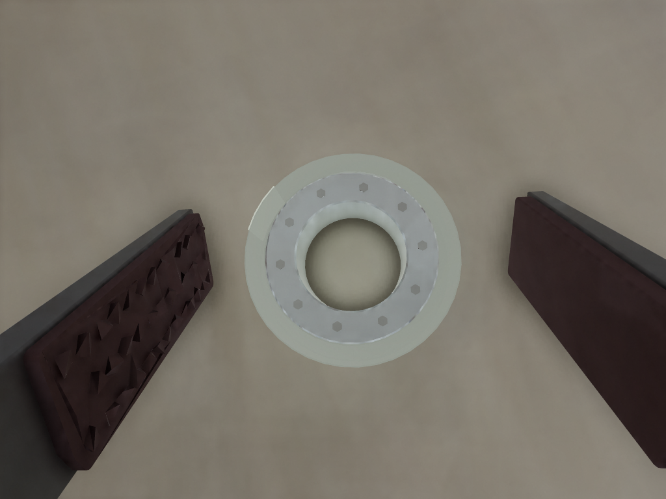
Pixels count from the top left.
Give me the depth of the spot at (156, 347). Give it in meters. ~0.073 meters
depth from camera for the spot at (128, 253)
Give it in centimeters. ~7.4 centimeters
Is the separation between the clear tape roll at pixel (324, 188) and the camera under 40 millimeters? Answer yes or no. No
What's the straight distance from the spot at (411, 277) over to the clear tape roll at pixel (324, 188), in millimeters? ~29 millimeters
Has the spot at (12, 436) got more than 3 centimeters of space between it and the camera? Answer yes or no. Yes
